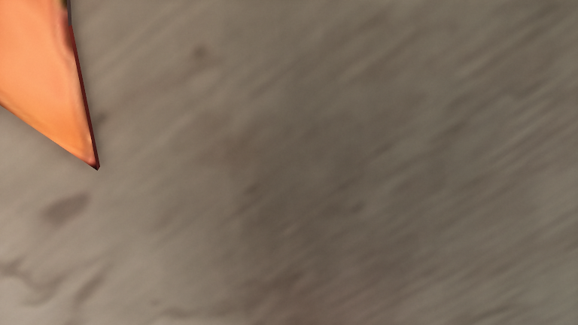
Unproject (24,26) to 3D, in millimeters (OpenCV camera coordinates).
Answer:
(-38, -20, 94)

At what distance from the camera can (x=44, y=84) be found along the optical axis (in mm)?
98

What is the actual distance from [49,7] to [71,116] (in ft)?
0.06

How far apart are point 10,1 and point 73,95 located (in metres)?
0.02

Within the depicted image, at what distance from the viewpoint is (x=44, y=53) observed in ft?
0.31

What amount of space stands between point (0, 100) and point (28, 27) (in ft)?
0.04

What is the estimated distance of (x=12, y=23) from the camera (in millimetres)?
94

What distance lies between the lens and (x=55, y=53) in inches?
3.77

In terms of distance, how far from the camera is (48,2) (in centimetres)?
9.2

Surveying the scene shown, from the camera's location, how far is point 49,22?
9.4 cm

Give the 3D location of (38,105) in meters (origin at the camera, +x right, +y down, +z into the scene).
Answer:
(-0.038, -0.009, 0.099)

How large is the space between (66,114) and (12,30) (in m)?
0.01

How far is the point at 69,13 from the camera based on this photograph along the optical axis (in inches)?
3.70

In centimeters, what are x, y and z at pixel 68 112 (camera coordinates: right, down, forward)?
(-3.4, -0.8, 10.0)

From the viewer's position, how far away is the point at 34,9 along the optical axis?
9.3cm

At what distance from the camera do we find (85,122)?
0.10m
